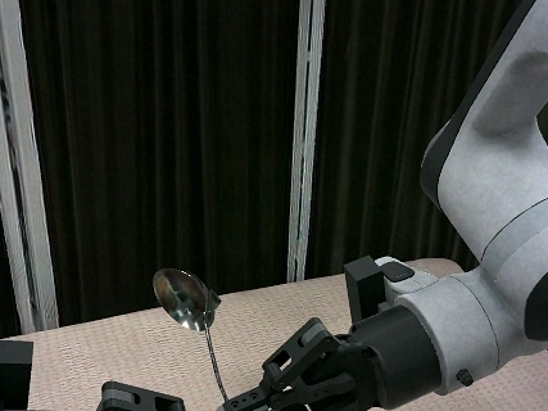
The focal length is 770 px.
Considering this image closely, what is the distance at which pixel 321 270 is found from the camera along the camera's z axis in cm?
138.8

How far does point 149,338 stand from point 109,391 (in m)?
0.47

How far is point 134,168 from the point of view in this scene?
106.0 centimetres

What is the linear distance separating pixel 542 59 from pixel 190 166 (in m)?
0.73

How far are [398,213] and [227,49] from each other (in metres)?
0.37

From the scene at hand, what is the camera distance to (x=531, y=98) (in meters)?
0.55

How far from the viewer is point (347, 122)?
1.23 m

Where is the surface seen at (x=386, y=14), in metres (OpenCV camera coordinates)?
(0.161, -0.272, 1.102)

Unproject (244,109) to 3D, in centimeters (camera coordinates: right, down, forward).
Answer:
(-4.5, -14.7, 118.2)

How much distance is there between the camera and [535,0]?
47.7 cm

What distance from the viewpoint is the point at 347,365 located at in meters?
0.60

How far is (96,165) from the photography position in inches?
39.55

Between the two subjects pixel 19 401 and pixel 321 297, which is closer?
pixel 19 401

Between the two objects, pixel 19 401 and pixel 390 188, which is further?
pixel 390 188

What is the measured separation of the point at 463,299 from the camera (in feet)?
2.02

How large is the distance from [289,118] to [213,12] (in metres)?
0.24
